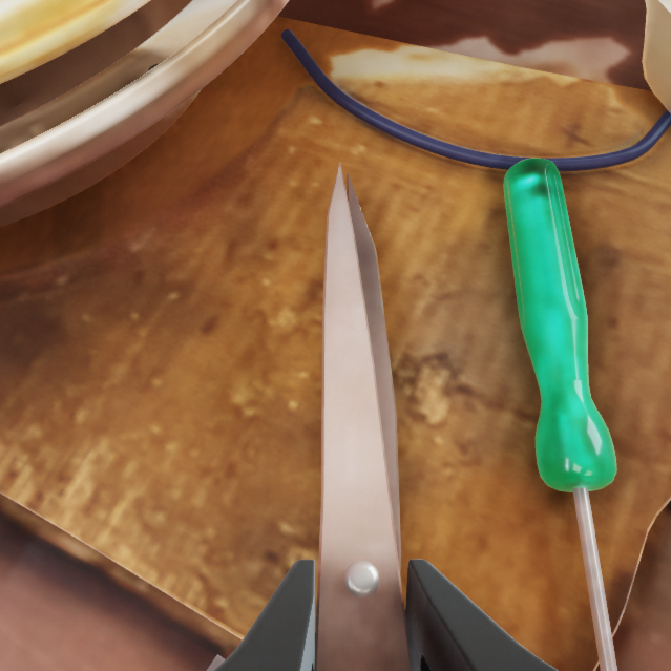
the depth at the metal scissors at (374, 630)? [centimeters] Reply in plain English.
10.1 cm or so.
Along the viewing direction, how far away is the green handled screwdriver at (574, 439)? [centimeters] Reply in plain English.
Around 12.8 cm.
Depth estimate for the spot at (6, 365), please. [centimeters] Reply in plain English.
Close to 15.1 cm.
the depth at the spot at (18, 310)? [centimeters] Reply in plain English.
Looks like 15.8 cm.
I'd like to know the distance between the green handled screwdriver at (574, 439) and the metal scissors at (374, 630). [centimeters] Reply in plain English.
Roughly 5.8 cm.
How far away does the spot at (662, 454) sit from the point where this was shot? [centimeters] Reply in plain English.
Around 14.2 cm.
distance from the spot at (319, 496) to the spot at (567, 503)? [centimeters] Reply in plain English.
Around 5.5 cm.
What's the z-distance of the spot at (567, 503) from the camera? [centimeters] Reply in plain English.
Roughly 13.7 cm.
